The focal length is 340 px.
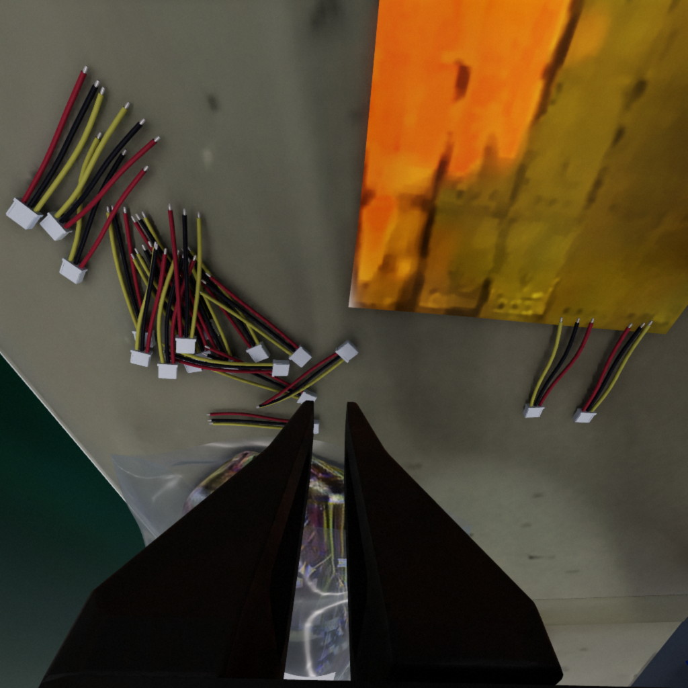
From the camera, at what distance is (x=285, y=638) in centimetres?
8.0

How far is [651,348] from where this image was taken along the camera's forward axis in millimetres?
133

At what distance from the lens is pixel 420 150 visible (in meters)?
0.097

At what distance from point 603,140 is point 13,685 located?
679 mm

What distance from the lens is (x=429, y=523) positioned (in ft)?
0.183

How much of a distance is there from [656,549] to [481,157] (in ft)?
0.855

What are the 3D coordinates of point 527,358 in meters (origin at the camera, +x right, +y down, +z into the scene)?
(0.073, 0.006, 0.136)

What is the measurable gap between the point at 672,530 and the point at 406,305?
22.2cm

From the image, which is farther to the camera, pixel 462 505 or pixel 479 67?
pixel 462 505

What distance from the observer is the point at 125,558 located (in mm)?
234

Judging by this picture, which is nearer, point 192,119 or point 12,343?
point 192,119

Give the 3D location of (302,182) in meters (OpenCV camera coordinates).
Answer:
(-0.013, -0.049, 0.103)

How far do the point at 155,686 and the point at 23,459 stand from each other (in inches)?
8.41

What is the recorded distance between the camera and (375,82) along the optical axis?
8.9 cm

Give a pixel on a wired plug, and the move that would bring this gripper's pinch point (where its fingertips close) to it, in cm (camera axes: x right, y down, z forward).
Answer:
(182,346), offset (-5.4, -2.3, 0.7)

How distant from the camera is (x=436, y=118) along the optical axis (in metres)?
0.093

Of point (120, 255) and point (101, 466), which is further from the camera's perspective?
point (101, 466)

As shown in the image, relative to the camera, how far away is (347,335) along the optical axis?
0.131 metres
